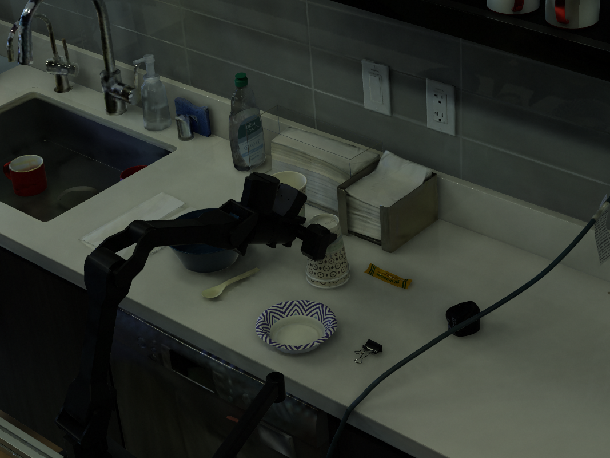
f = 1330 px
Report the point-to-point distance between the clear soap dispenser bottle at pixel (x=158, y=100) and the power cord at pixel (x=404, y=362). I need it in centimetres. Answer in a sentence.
Measured point to point, the clear soap dispenser bottle at pixel (x=158, y=100) and the power cord at pixel (x=404, y=362) are 119 cm apart.
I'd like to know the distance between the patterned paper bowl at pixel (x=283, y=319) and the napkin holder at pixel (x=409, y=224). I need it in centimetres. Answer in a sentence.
The segment joining the patterned paper bowl at pixel (x=283, y=319) and the napkin holder at pixel (x=409, y=224) has a length of 37 cm.
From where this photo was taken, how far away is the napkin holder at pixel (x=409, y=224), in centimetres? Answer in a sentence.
The napkin holder at pixel (x=409, y=224) appears at a camera distance of 273 cm.
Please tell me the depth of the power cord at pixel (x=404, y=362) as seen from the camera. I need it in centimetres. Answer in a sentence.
The power cord at pixel (x=404, y=362) lies at roughly 230 cm from the camera.
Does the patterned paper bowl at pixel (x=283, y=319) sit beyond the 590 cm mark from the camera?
No
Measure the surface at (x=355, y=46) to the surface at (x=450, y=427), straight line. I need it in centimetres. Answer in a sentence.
The 3D distance between the surface at (x=355, y=46) and the surface at (x=450, y=427) comes to 90 cm.
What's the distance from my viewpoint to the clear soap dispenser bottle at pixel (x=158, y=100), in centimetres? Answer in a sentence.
The clear soap dispenser bottle at pixel (x=158, y=100) is at a depth of 321 cm.
